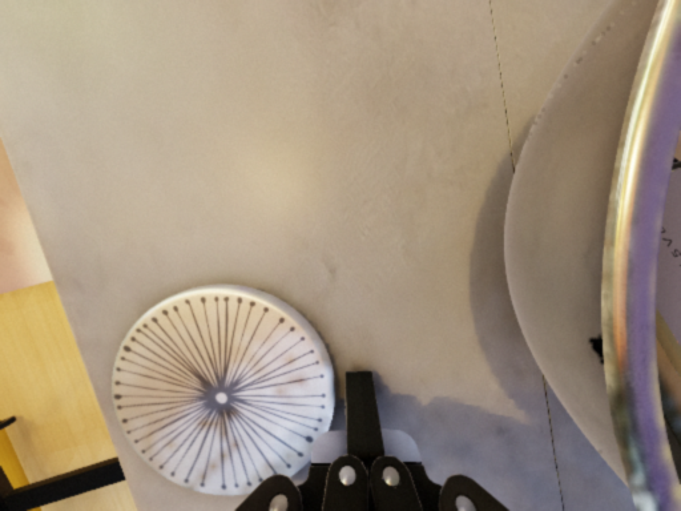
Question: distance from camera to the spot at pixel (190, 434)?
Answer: ~0.105 meters.

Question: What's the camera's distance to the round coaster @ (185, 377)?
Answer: ~0.102 meters.

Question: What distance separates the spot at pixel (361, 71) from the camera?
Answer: ~0.096 meters.

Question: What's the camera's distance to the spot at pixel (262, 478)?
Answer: ~0.107 meters.

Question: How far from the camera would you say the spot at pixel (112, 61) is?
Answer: ~0.096 meters.

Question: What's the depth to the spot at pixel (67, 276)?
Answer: ~0.106 meters.

